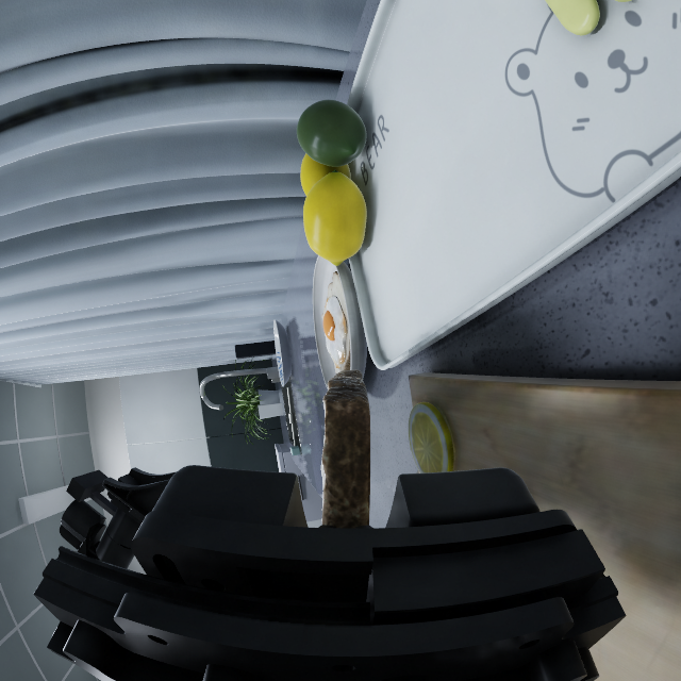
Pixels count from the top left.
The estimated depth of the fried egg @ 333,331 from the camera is forty-two centimetres.
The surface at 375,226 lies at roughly thirty-two centimetres from the camera.
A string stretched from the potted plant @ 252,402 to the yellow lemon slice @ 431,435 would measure one hundred ninety-four centimetres.
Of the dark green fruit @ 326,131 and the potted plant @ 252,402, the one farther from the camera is the potted plant.
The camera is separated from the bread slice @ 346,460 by twelve centimetres.
